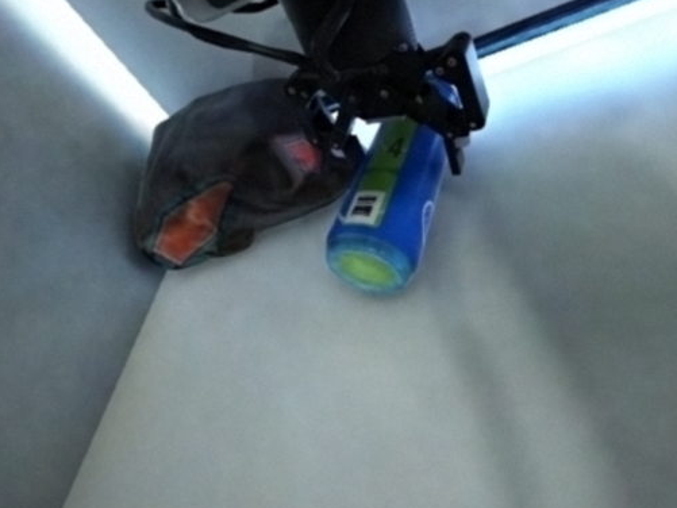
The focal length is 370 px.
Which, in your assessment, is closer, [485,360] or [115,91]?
[485,360]

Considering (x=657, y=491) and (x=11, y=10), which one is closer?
(x=657, y=491)

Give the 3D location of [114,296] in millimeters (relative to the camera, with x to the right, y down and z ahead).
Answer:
(-204, 36, 382)

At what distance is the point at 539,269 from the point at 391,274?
104 mm

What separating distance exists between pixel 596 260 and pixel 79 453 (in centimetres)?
40.7

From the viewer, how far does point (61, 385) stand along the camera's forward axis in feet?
1.068

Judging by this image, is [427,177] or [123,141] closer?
[427,177]

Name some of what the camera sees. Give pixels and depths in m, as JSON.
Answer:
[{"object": "blue cylindrical container", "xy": [358, 237], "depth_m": 0.241}]

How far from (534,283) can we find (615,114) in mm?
192

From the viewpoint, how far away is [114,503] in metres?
0.290

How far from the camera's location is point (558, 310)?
219 millimetres

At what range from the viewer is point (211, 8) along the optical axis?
0.177 m

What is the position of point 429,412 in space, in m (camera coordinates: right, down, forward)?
(0.057, 0.093, 0.223)

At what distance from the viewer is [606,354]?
194mm

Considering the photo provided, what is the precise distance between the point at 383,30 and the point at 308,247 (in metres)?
0.209

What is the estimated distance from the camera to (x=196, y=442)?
0.945ft

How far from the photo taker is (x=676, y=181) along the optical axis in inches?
9.02

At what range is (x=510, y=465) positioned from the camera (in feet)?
0.620
